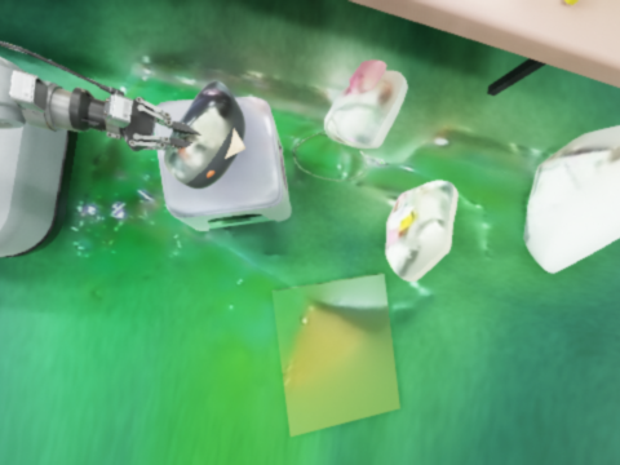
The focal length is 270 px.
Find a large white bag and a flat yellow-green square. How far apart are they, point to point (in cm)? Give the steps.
Large white bag: at (567, 224), depth ≈ 118.5 cm
Flat yellow-green square: at (328, 377), depth ≈ 115.7 cm
Gap across the image ≈ 122.0 cm
Depth gap = 118.5 - 115.7 = 2.8 cm
Total distance = sqrt(gap across the image^2 + depth gap^2) = sqrt(122.0^2 + 2.8^2) = 122.0 cm
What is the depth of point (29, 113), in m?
0.42
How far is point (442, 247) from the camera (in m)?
1.05
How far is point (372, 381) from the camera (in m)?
1.19
